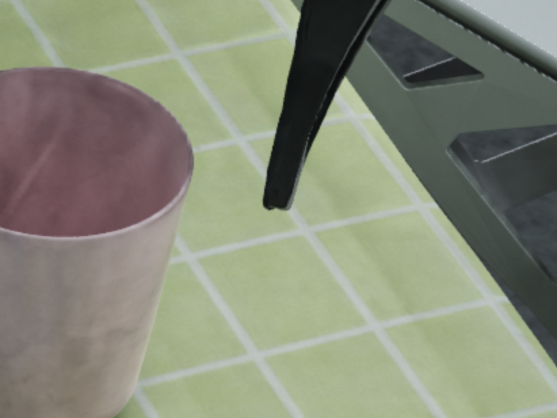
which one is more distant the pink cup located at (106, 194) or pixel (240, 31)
Pixel (240, 31)
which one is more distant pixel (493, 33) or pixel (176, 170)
Pixel (493, 33)
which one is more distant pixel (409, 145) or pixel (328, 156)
Pixel (409, 145)
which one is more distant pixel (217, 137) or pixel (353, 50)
Pixel (217, 137)
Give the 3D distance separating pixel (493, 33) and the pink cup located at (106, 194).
27.5 cm
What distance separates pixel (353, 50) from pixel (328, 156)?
14.3 cm
